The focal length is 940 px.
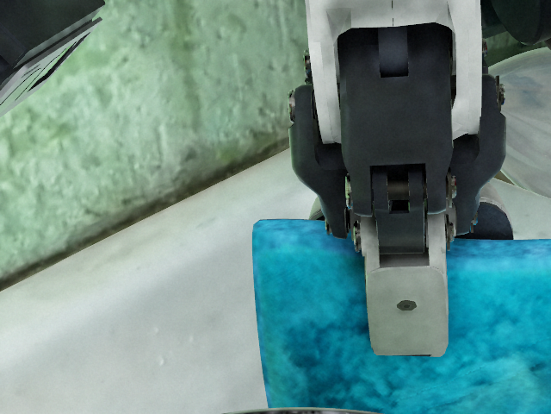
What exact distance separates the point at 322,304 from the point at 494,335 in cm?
4.8

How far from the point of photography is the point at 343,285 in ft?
0.84

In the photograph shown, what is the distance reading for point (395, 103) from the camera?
20.2 centimetres

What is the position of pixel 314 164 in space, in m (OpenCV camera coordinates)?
(0.009, -0.010, 0.222)

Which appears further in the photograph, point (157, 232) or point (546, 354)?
point (157, 232)

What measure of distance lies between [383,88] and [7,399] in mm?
278

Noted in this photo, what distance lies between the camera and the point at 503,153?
218 mm

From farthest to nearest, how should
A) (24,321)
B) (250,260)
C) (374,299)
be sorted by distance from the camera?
(250,260) → (24,321) → (374,299)

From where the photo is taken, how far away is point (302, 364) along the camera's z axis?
0.871ft

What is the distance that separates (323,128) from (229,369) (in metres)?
0.31

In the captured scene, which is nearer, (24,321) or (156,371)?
(24,321)

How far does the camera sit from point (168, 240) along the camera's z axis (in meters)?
0.47

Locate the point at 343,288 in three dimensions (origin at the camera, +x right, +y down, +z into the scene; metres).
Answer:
(0.019, 0.022, 0.256)

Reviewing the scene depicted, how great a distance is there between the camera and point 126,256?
0.46m

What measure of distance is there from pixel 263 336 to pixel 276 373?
12 millimetres

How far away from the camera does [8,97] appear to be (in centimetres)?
21.5

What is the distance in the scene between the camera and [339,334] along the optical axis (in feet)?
0.85

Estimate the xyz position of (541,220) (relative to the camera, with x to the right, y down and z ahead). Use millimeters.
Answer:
(128, 6, 453)

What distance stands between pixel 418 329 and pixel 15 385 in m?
0.23

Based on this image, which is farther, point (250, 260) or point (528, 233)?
point (250, 260)

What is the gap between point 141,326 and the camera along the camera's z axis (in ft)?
1.50

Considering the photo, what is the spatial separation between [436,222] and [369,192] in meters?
0.03

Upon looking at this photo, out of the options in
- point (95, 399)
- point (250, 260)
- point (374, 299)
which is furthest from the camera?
point (250, 260)
